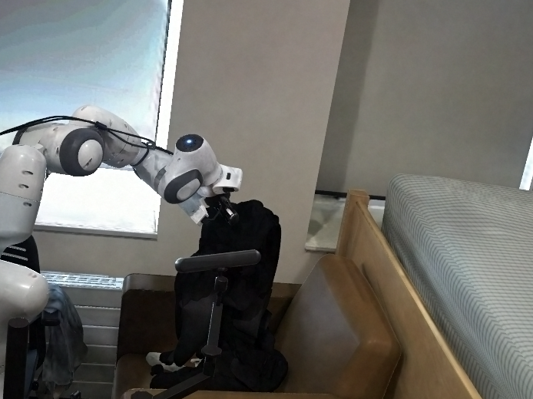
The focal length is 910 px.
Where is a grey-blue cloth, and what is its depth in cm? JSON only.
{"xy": [54, 376], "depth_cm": 274.8}
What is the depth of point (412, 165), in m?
3.653
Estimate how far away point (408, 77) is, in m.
3.499
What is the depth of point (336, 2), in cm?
295.7
